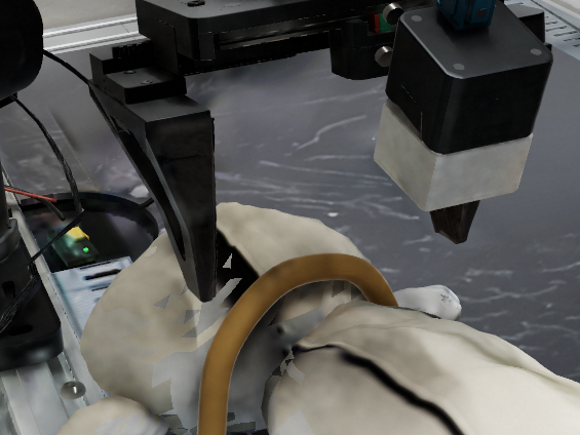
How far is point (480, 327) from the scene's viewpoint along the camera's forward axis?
1.794 feet

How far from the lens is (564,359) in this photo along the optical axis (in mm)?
525

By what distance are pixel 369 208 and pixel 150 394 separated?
0.733ft

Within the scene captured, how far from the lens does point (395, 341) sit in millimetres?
416

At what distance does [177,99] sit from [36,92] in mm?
421

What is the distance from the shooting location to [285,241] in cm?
47.2

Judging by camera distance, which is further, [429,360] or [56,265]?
[56,265]

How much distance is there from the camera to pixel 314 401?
1.320 feet

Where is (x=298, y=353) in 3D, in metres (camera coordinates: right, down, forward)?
(0.003, 0.047, 0.443)

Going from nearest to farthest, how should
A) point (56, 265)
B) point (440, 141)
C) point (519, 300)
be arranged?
point (440, 141) → point (519, 300) → point (56, 265)

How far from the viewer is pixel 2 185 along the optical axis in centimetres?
59.0

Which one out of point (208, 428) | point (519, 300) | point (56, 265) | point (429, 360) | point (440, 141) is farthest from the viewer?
point (56, 265)

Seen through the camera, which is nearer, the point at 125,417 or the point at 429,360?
the point at 429,360

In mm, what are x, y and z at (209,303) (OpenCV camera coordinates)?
(-28, 30, 449)

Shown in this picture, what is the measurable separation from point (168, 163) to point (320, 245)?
0.107 meters

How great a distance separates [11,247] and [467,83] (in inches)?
13.14

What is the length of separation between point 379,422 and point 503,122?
0.107 meters

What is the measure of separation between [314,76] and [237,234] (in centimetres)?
34.8

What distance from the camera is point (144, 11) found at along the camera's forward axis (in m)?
0.415

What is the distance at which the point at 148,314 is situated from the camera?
45.2 centimetres

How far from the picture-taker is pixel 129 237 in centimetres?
64.7

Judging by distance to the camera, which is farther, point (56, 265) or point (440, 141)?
point (56, 265)

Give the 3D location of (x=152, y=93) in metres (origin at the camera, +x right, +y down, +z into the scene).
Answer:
(-0.043, -0.039, 0.393)
